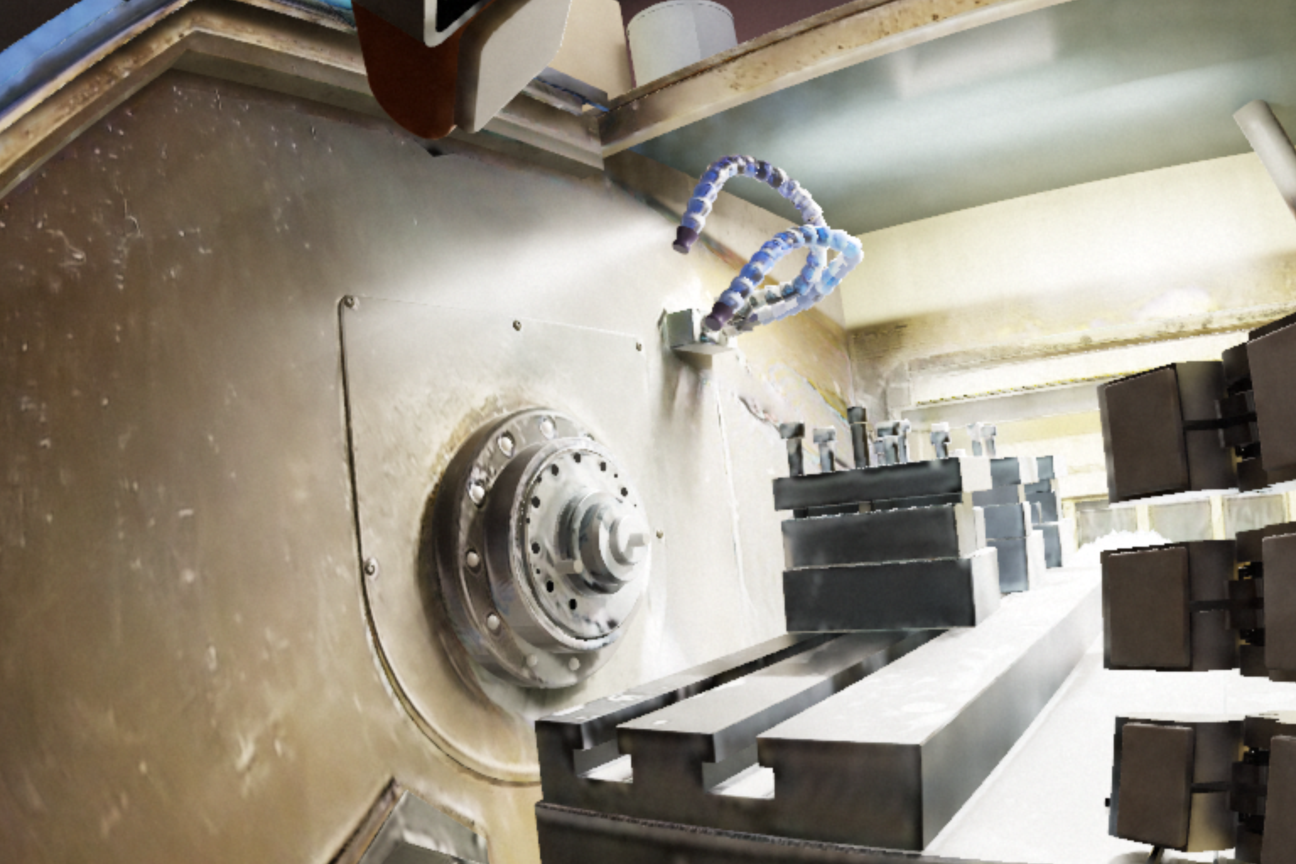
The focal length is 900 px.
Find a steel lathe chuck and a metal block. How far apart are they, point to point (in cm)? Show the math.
Steel lathe chuck: pixel (527, 534), depth: about 56.2 cm
Metal block: pixel (880, 554), depth: about 39.4 cm
Difference across the image: about 16.7 cm
Depth difference = 56.2 - 39.4 = 16.8 cm
Total distance = sqrt(difference across the image^2 + depth difference^2) = sqrt(16.7^2 + 16.8^2) = 23.7 cm
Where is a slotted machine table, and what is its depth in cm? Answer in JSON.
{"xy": [866, 770], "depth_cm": 21.6}
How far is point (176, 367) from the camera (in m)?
0.446
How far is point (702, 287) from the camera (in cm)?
84.1
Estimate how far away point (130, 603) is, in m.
0.420
